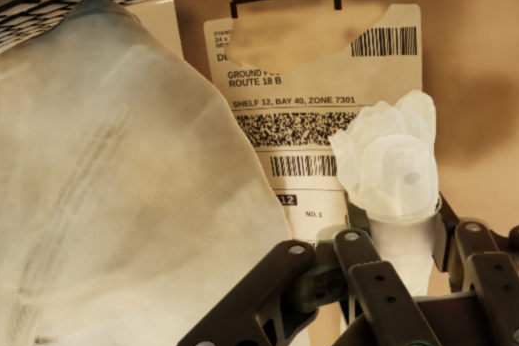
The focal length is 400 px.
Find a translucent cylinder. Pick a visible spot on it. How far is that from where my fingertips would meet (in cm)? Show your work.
Where the fingertips would meet: at (389, 208), depth ≈ 17.4 cm
Translucent cylinder: at (391, 168), depth ≈ 14.0 cm
Ahead = object depth - fingertip depth = 14.0 - 17.4 = -3.4 cm
Right of the fingertips ≈ -0.6 cm
Down from the fingertips ≈ -1.6 cm
Straight-line distance = √(ahead² + right² + down²) = √((-3.4)² + (-0.6)² + (-1.6)²) = 3.8 cm
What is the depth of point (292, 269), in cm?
11.4
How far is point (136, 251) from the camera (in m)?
0.115
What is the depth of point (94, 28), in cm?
13.3
